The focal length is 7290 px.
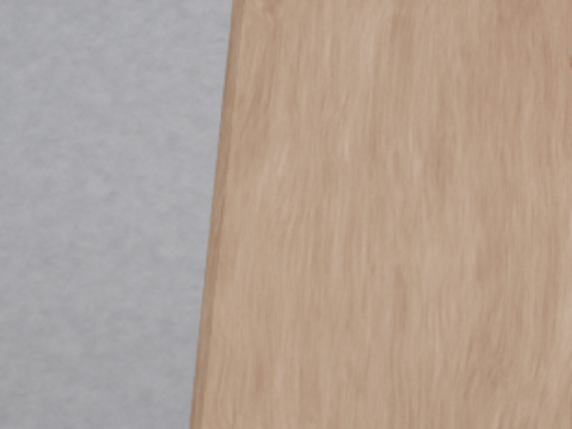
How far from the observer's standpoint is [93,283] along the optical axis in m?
5.354

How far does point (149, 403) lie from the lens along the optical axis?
5.261 meters

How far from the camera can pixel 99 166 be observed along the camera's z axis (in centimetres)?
544.3

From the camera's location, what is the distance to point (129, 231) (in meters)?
5.391

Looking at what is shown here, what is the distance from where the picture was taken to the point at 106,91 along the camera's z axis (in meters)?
5.500

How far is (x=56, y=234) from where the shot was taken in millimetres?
5392
